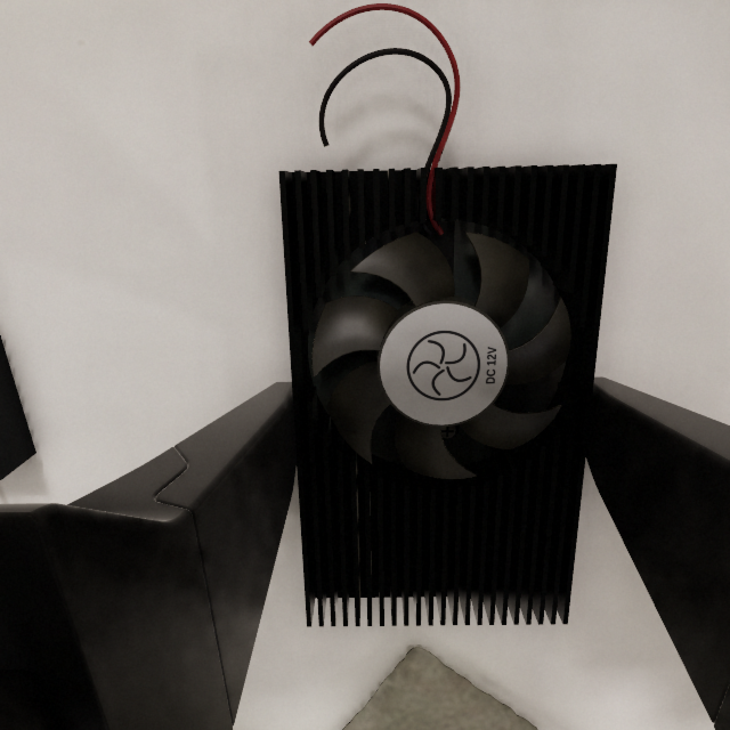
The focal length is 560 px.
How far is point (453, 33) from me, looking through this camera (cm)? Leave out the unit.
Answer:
10.8
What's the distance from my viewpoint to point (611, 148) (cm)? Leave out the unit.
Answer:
11.4
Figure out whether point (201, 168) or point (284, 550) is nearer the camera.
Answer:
point (201, 168)
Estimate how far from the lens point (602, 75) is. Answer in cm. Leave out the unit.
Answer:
11.0
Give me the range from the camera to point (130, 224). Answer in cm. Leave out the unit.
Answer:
12.0
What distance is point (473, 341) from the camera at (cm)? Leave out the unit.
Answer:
10.0
